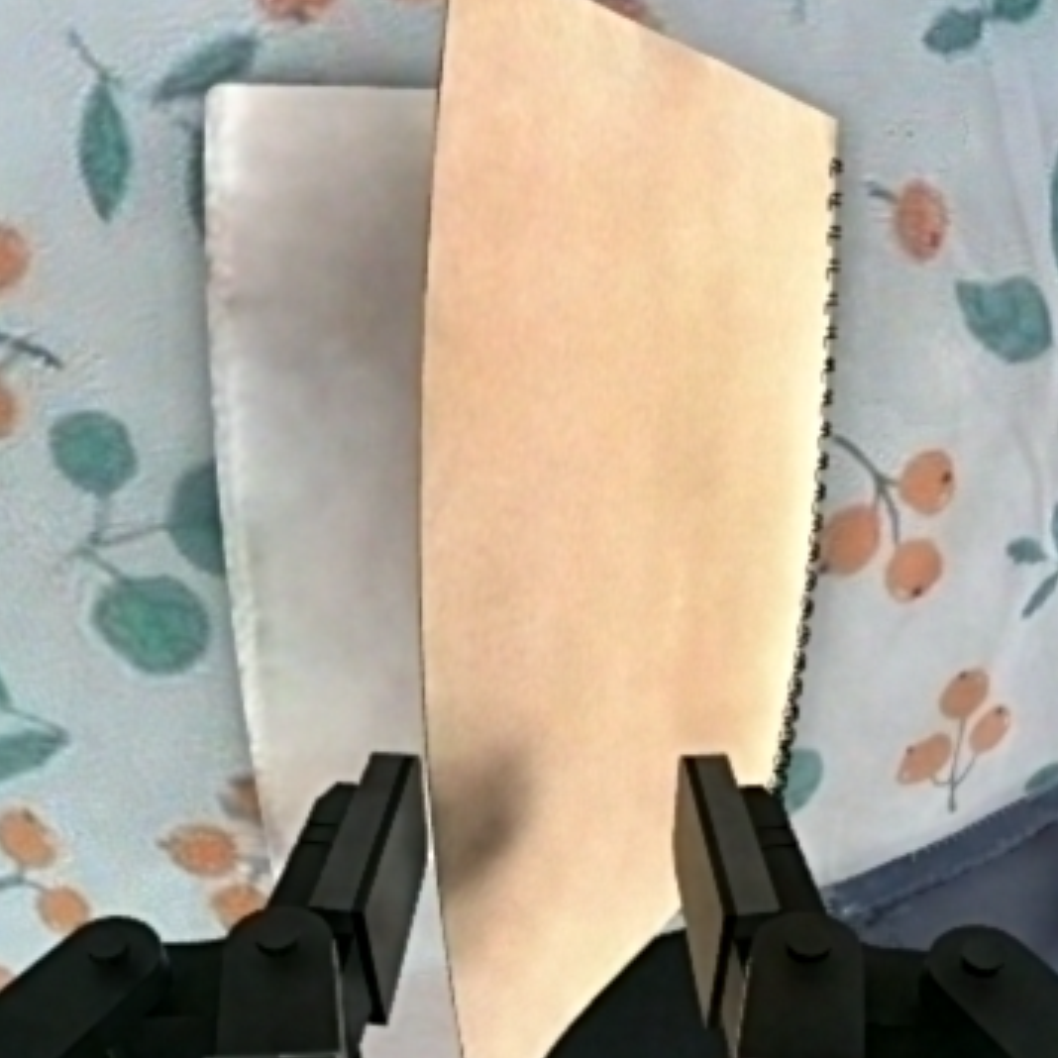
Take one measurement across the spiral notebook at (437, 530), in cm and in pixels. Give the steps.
Real size ≈ 14.5 cm
Edges: (222, 530), (820, 530)
Apparent size = 820 − 222 = 598 px
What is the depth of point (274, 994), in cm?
6.6
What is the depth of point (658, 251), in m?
0.136
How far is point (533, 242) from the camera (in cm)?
10.5
